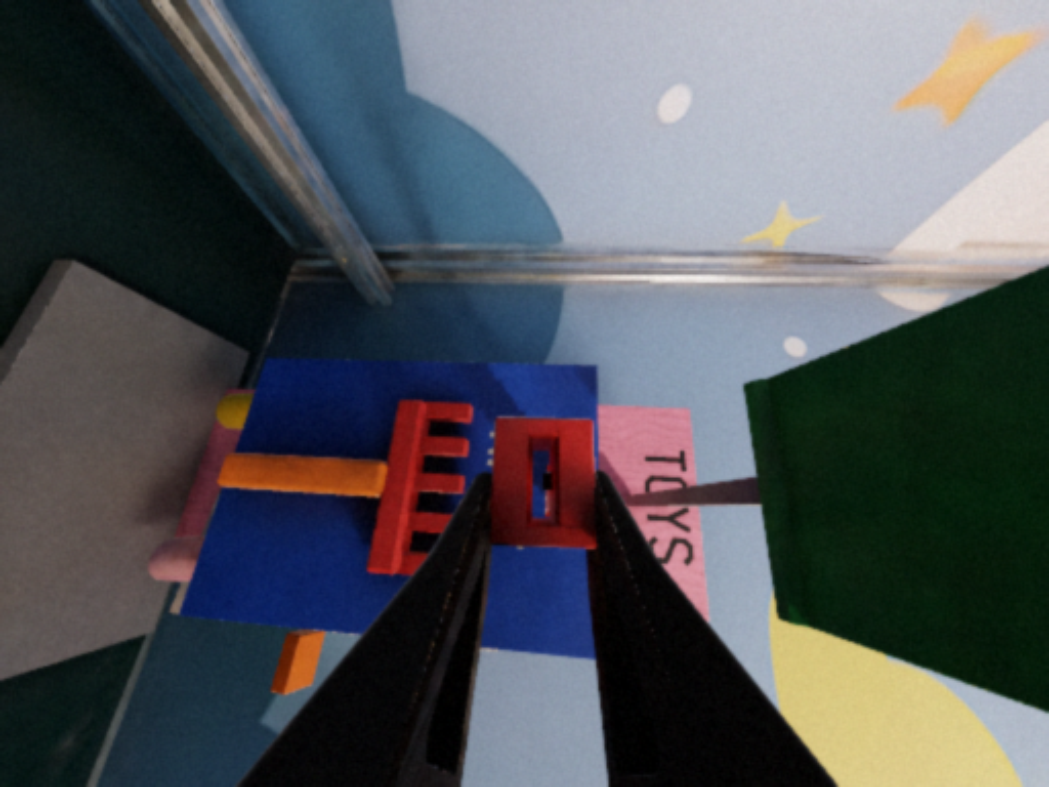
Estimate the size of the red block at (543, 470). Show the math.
Physical span ~ 3.3 cm
Opposite edges: (542, 547), (545, 418)
Span in pixels = sqrt((545 - 542)**2 + (547 - 418)**2) = 129 px
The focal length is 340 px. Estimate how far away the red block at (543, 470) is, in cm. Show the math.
Distance from the camera = focal length * physical span / span in pixels = 340 * 3.3 / 129 = 8.7 cm
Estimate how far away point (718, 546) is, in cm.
31.7
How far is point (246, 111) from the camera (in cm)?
24.8
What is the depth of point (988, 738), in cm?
26.4
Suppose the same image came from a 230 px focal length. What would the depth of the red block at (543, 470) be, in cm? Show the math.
Distance from the camera = focal length * physical span / span in pixels = 230 * 3.3 / 129 = 5.9 cm
